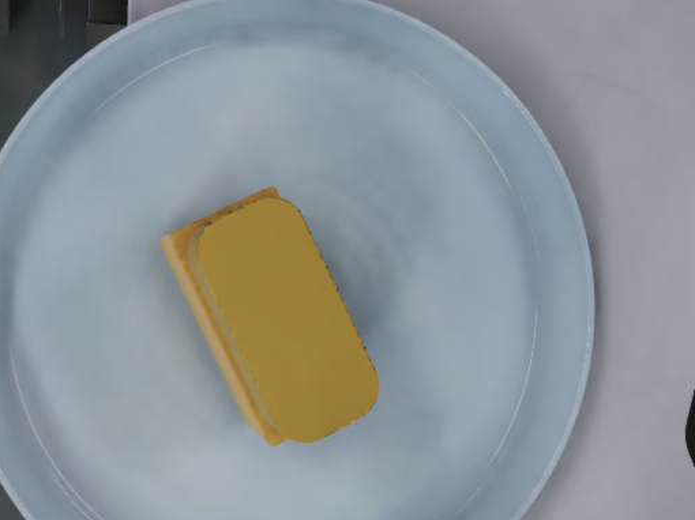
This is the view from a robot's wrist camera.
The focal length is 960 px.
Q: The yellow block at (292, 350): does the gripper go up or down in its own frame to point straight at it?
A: The gripper should go down.
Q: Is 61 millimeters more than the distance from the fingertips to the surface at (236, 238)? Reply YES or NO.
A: NO
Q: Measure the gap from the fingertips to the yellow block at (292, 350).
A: Looks like 11.9 centimeters.
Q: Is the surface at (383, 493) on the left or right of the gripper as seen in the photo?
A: Right, I think.
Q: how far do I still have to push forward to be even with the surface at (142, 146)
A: The surface at (142, 146) is 17.7 centimeters ahead.
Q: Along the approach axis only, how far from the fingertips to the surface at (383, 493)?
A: 14.7 centimeters forward.
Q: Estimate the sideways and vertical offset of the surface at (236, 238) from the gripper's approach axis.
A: Move the gripper 1.2 centimeters left and 2.7 centimeters down.
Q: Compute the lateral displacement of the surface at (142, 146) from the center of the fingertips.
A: 4.1 centimeters left, more or less.
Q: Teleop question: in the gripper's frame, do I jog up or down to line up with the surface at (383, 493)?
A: In the tool frame, the vertical direction toward the surface at (383, 493) is down.
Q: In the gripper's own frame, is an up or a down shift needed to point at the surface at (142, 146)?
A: It's down.
